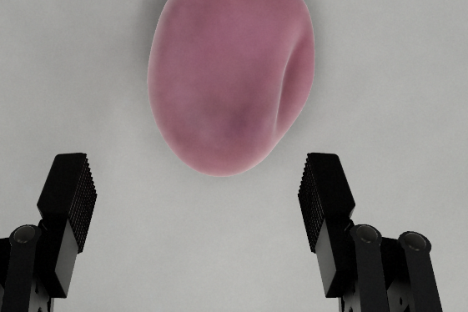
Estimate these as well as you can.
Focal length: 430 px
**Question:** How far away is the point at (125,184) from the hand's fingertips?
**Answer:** Approximately 3.3 inches.

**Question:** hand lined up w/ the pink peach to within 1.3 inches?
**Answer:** yes

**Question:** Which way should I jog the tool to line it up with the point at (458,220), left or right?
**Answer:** Looks like right.

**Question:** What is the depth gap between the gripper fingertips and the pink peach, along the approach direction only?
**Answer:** Still 1.0 inches.

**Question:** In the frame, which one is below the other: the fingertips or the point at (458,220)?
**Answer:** In the frame, the point at (458,220) is below the fingertips.

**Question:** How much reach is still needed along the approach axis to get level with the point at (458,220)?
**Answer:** Roughly 1.6 inches.

